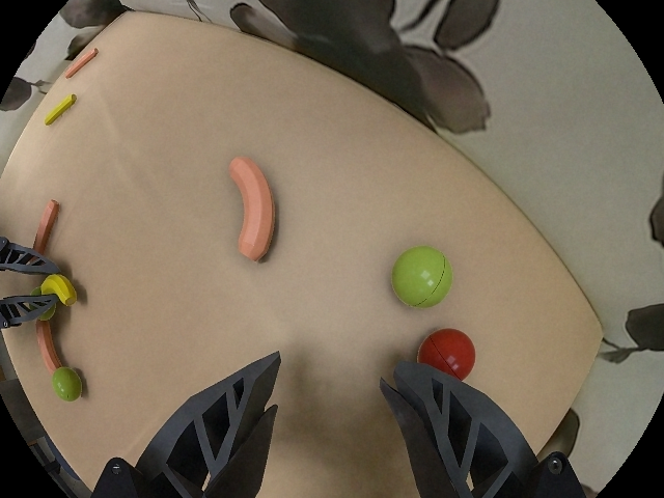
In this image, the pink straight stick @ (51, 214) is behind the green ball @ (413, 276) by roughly 2.6 centimetres.
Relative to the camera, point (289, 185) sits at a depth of 15.4 centimetres.
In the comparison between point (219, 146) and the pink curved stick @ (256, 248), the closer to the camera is the pink curved stick @ (256, 248).
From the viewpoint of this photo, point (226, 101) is 16.5 centimetres away.
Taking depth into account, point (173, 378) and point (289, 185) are 15.8 centimetres apart.
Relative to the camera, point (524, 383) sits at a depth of 13.5 centimetres.
